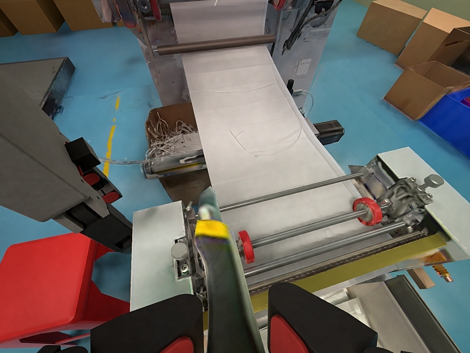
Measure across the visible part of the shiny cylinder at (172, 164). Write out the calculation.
True span ≈ 7.6 cm
Endpoints: (170, 154), (174, 174)
Span in pixels = √((174 − 170)² + (174 − 154)²) = 20 px
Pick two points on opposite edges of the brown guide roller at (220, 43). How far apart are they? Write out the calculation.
True span ≈ 39.2 cm
Endpoints: (154, 51), (275, 37)
Span in pixels = √((275 − 154)² + (51 − 37)²) = 122 px
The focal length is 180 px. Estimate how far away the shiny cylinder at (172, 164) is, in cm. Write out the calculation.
Distance from the camera = focal length × true span / span in pixels = 180 × 7.6 / 20 = 68.4 cm
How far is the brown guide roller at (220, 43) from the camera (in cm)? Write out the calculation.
Distance from the camera = focal length × true span / span in pixels = 180 × 39.2 / 122 = 57.8 cm
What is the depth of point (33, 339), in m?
0.644
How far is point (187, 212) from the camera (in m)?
0.298
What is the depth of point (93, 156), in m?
0.245
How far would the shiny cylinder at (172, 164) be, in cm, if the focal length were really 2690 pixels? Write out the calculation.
Distance from the camera = focal length × true span / span in pixels = 2690 × 7.6 / 20 = 1022.2 cm
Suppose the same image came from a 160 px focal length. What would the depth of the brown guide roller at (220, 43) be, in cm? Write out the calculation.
Distance from the camera = focal length × true span / span in pixels = 160 × 39.2 / 122 = 51.4 cm
